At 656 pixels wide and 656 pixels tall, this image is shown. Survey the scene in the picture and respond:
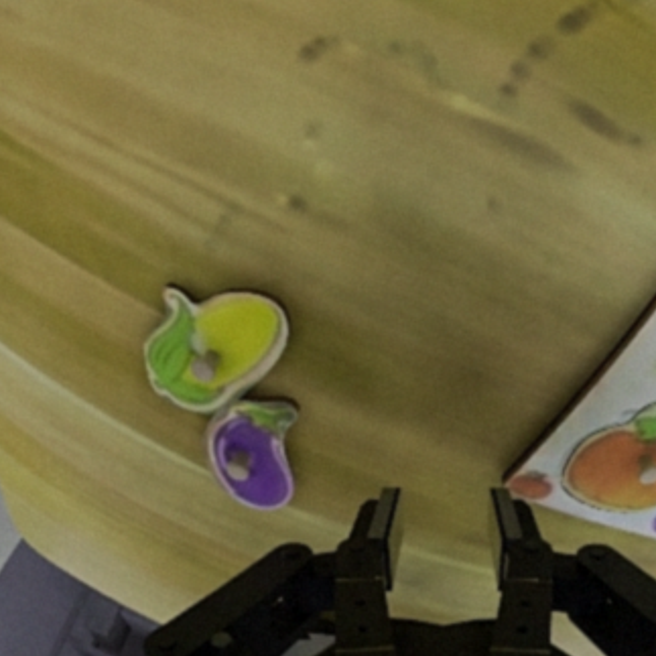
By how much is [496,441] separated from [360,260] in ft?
0.310

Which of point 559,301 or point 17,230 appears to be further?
point 17,230

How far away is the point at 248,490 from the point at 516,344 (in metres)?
0.150

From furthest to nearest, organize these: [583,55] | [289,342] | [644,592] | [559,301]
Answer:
[289,342] > [559,301] > [583,55] > [644,592]

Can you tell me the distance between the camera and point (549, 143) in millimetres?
122

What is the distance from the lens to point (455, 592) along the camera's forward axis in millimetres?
251

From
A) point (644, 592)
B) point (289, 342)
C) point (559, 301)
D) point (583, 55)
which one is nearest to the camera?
point (644, 592)

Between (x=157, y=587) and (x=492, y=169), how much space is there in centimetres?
39.8

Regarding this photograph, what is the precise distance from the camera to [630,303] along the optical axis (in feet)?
0.457

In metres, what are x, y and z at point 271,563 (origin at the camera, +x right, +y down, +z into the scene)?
(-0.019, 0.066, 0.122)

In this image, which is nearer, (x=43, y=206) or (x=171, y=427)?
(x=43, y=206)

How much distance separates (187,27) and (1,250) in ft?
0.498

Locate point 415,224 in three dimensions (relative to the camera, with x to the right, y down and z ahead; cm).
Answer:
(2.7, -3.3, 14.6)

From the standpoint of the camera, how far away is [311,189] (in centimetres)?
14.8

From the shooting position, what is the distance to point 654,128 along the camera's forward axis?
0.358ft

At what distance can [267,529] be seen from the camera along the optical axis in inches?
9.87

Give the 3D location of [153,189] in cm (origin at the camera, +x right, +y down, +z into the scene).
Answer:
(-6.7, -4.8, 16.3)

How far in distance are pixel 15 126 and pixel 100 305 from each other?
0.292ft

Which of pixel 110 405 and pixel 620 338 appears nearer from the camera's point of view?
pixel 620 338

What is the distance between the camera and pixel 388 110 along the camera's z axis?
0.130m

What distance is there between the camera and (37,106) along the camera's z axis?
159 millimetres

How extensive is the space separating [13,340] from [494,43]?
0.895ft

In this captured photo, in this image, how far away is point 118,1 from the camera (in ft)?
0.430
